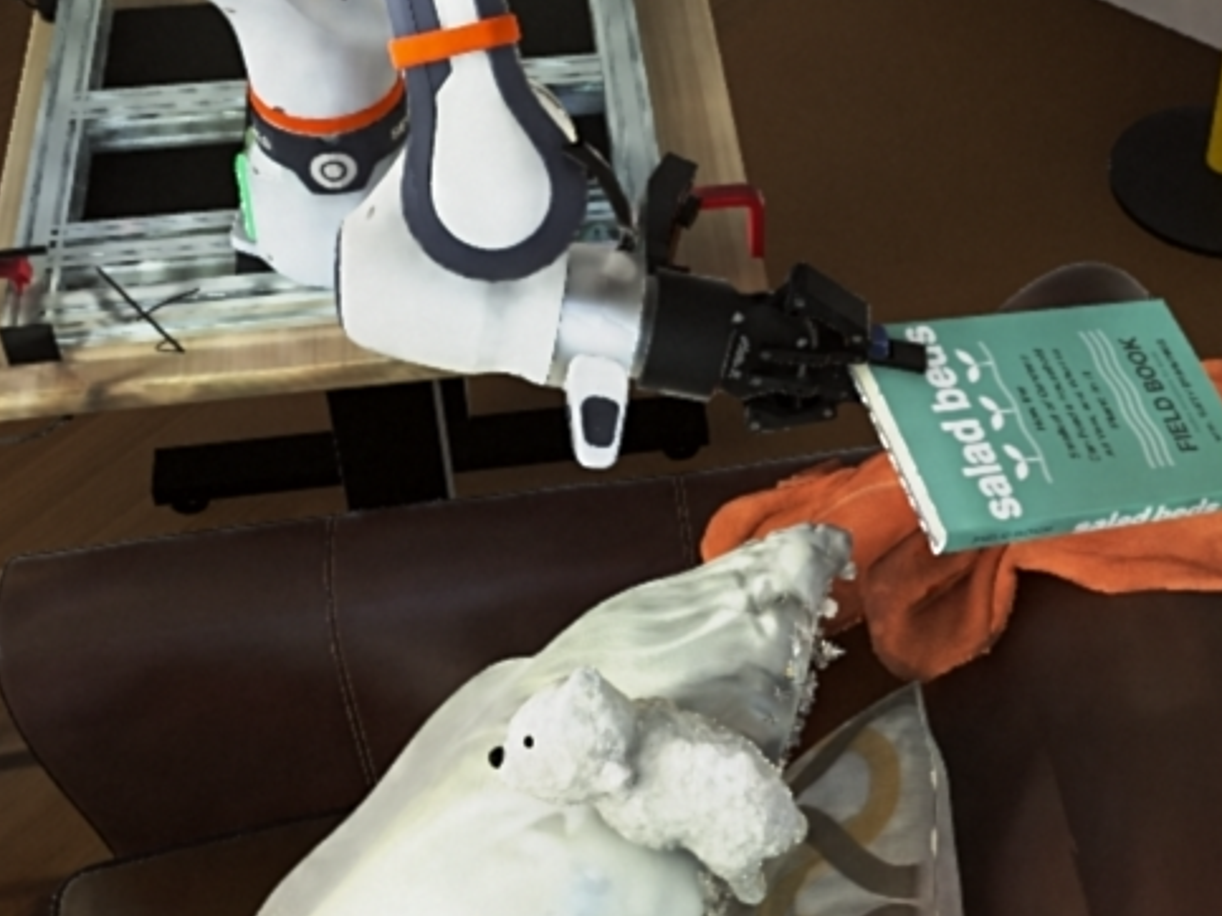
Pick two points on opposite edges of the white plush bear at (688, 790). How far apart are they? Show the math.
Actual span: about 17.2 cm
Endpoints: (519, 708), (794, 842)
Apparent span = sqrt((794 - 519)^2 + (842 - 708)^2) = 306 px
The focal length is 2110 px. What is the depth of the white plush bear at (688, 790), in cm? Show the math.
Distance = focal length * actual span / apparent span = 2110 * 17.2 / 306 = 118.6 cm
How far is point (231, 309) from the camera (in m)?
1.639
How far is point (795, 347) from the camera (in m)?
1.277
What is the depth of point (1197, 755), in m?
1.283
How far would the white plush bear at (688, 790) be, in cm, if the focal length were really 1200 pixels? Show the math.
Distance = focal length * actual span / apparent span = 1200 * 17.2 / 306 = 67.5 cm
